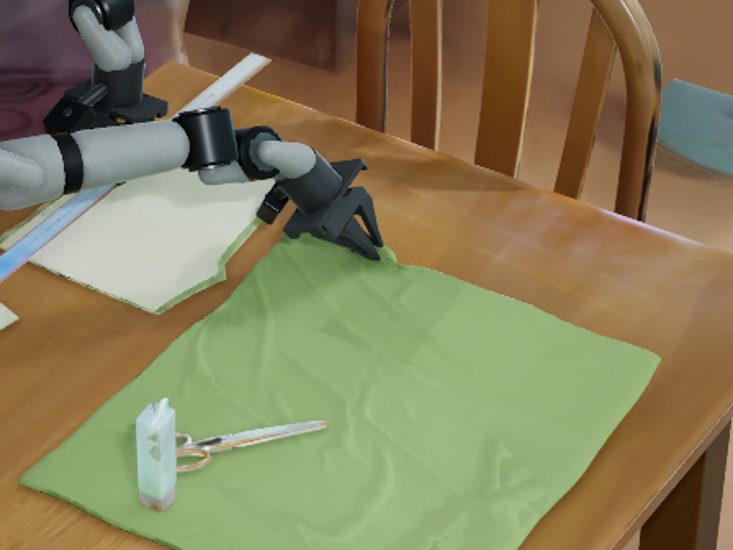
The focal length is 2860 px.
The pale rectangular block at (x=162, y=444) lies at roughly 2.79 meters from the camera.
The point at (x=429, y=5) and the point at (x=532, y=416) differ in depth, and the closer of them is the point at (x=532, y=416).
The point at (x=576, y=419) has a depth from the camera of 2.95 meters.
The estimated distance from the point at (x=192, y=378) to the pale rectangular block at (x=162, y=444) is 0.23 meters.
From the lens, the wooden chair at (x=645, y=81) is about 3.31 meters away.
